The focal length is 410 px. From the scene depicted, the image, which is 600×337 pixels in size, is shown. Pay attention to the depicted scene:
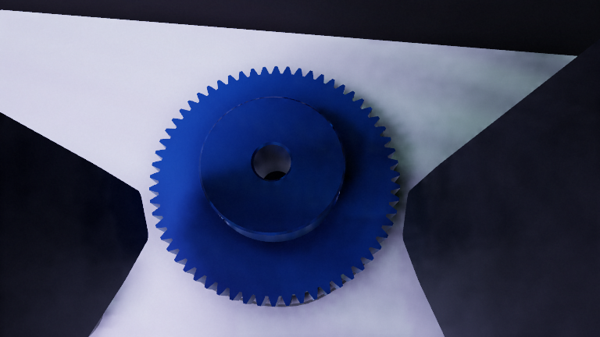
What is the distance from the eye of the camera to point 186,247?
0.321 feet

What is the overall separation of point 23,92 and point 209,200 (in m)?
0.076

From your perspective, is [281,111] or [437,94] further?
[437,94]

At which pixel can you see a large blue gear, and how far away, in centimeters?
(226, 199), 9.1 centimeters

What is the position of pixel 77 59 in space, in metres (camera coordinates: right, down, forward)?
(-0.068, -0.033, 0.126)

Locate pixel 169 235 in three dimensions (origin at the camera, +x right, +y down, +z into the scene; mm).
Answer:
(-31, 16, 99)

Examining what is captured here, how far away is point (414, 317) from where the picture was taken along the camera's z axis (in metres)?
0.102

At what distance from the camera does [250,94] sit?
11.0 cm

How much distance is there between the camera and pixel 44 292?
5.4 centimetres

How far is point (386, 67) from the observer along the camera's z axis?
0.124 m

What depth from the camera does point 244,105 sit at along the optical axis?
9.8cm

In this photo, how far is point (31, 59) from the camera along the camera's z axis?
0.126 m

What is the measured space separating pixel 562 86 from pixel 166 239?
8.7 centimetres

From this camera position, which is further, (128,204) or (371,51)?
(371,51)

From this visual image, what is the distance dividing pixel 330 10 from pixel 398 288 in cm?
9.1

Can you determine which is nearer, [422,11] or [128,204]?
[128,204]

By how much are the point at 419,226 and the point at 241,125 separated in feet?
0.150

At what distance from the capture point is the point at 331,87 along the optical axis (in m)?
0.111
